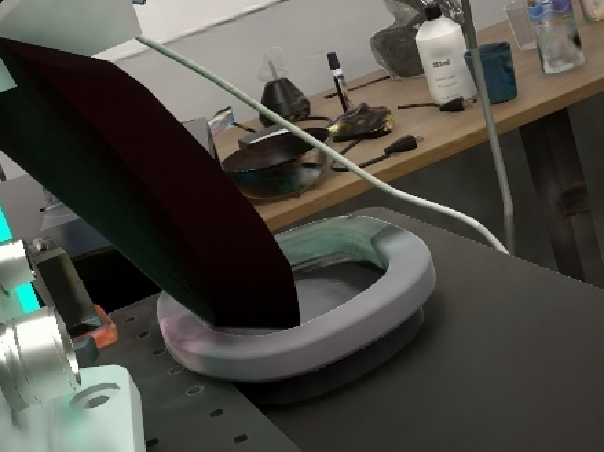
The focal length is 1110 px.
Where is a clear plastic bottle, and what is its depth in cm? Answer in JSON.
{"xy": [552, 14], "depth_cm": 172.4}
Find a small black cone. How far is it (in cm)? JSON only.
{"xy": [289, 94], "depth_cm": 199.0}
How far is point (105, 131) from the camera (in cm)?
38.4
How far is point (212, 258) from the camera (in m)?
0.392
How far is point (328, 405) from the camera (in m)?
0.406
